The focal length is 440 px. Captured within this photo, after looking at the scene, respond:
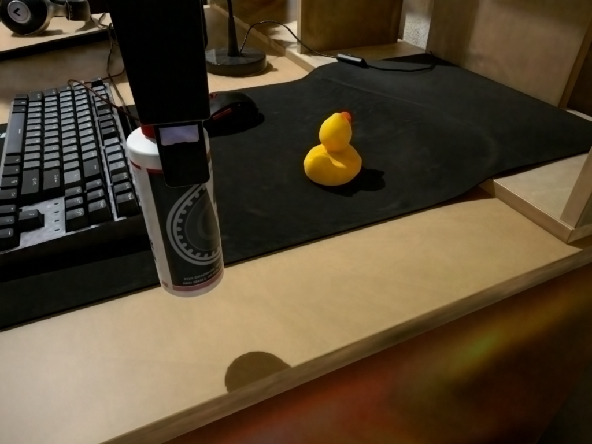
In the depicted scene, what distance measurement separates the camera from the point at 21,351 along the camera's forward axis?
1.024 feet

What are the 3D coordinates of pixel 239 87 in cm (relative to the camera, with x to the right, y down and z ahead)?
(-9.4, -22.5, 74.0)

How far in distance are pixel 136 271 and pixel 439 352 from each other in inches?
11.04

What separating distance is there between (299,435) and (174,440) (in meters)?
0.12

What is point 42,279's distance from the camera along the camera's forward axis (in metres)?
0.36

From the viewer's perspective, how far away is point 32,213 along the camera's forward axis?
1.277 ft

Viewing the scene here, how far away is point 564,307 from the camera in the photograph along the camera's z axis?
48.5 centimetres

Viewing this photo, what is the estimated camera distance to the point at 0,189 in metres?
0.42

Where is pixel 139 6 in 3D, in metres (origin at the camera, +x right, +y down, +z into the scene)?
(-0.046, -0.064, 0.130)

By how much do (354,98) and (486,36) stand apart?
0.837ft

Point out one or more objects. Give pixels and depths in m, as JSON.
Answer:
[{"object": "inline cord switch", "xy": [352, 58], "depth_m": 0.753}, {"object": "black gooseneck desk lamp", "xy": [221, 58], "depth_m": 0.800}, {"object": "yellow rubber duck", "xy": [335, 147], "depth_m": 0.473}]

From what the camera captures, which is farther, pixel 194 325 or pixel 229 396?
pixel 194 325

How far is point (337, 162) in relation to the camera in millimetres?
475

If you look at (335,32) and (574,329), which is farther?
(335,32)

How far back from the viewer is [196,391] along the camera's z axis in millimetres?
288

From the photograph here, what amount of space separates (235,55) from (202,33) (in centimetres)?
71.1

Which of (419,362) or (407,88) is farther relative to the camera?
(407,88)

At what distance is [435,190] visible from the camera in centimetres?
47.7
